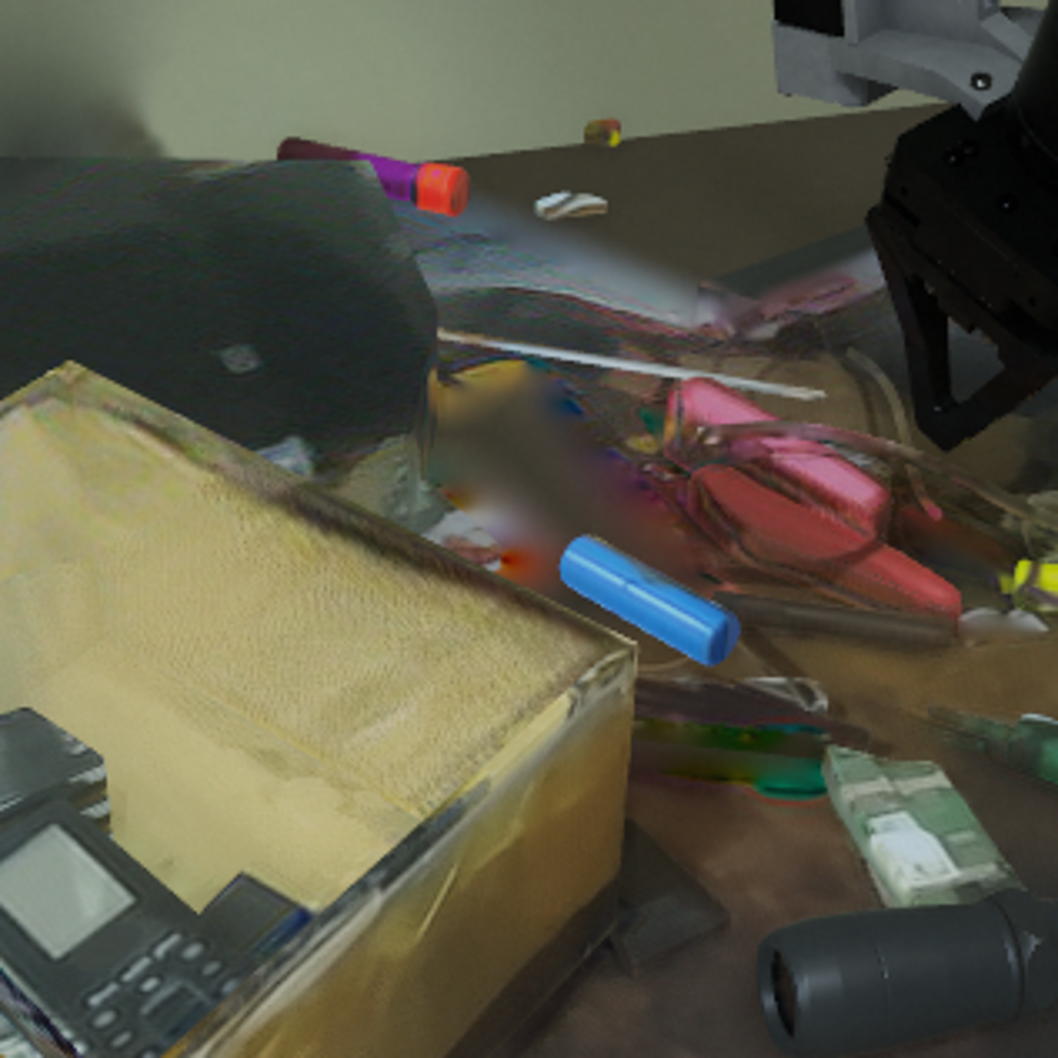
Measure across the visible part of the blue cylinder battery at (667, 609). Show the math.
Physical size ≈ 6.7 cm
Edges: (564, 552), (733, 646)
Size in the image = √((733 - 564)² + (646 - 552)²) = 193 px
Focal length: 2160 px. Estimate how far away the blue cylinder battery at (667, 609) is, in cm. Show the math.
Depth = focal length · physical size / size in the image = 2160 · 6.7 / 193 = 75.0 cm
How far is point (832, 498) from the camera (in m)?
0.75
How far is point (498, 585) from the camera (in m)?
0.56
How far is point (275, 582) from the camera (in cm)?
62.1
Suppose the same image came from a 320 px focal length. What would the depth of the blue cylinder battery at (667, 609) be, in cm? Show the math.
Depth = focal length · physical size / size in the image = 320 · 6.7 / 193 = 11.1 cm
